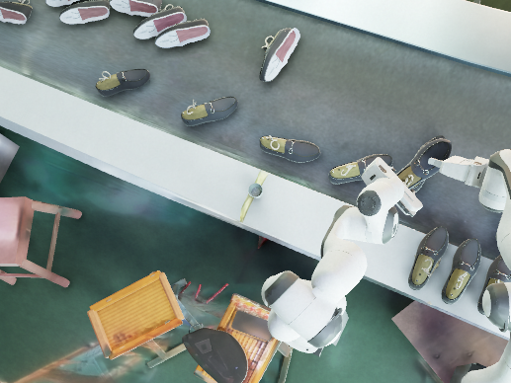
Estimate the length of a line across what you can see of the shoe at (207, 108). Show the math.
Real size ≈ 23.4 cm
Edge pixels: (180, 115), (238, 102)
Size in pixels = √((238 - 180)² + (115 - 102)²) = 59 px
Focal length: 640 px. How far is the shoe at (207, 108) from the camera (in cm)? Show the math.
Depth = focal length · real size / size in pixels = 640 · 23.4 / 59 = 253.8 cm
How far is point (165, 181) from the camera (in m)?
2.543
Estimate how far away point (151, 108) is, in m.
2.675
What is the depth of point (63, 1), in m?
2.882
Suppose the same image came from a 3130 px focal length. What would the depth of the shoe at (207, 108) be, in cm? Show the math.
Depth = focal length · real size / size in pixels = 3130 · 23.4 / 59 = 1241.4 cm
